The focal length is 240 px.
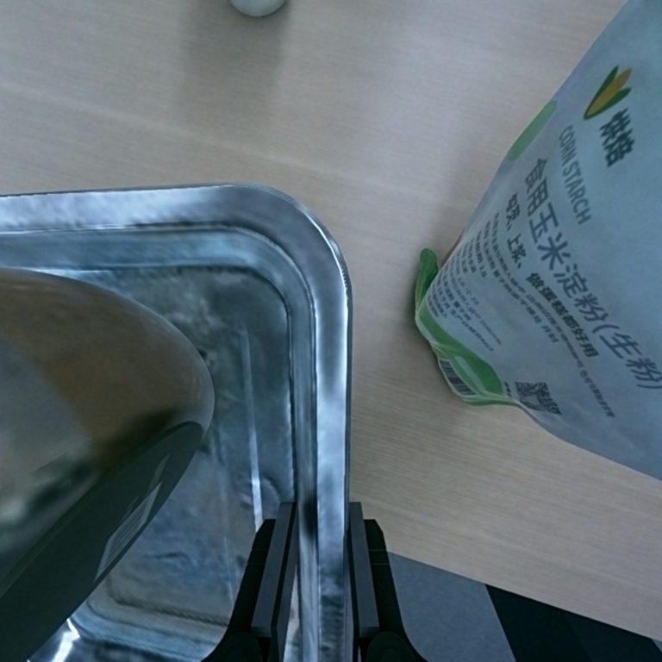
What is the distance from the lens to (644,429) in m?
0.082

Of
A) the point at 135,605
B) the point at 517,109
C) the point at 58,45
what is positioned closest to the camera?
the point at 135,605

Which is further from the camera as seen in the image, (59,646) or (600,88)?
(59,646)

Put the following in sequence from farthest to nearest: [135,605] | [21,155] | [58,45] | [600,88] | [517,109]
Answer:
[21,155] > [58,45] > [517,109] > [135,605] > [600,88]

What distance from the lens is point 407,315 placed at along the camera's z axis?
0.674 ft

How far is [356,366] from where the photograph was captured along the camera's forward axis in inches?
8.71

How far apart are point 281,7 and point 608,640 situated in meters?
0.808

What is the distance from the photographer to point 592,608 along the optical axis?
252mm

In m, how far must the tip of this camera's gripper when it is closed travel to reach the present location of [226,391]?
0.066

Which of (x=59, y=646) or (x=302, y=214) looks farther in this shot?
(x=59, y=646)

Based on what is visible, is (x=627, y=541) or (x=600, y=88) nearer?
(x=600, y=88)

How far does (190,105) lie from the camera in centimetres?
18.8

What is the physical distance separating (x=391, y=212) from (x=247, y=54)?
152mm

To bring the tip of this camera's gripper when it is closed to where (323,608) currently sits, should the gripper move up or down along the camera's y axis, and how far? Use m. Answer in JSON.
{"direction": "down", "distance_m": 0.027}

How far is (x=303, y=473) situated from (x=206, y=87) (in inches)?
10.51

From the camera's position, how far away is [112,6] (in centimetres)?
17.9

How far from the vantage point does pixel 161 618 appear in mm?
134

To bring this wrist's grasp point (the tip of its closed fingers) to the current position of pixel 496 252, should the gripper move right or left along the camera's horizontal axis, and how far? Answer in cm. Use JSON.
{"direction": "right", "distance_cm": 6.7}

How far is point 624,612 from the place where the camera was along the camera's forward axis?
0.249m

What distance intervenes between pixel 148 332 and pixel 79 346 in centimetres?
1.6

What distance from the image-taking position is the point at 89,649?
0.143 metres

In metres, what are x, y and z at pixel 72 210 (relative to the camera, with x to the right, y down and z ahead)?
(-0.077, -0.036, 0.073)

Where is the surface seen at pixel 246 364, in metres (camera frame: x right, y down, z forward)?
(-0.032, 0.013, 0.093)

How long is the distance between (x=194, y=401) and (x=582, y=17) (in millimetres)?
301

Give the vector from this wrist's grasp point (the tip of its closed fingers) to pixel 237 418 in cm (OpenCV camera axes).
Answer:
(-3.4, -4.4, 0.5)

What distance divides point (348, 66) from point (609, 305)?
21.5 centimetres

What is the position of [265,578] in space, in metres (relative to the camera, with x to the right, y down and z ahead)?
(-0.019, 0.073, 0.072)
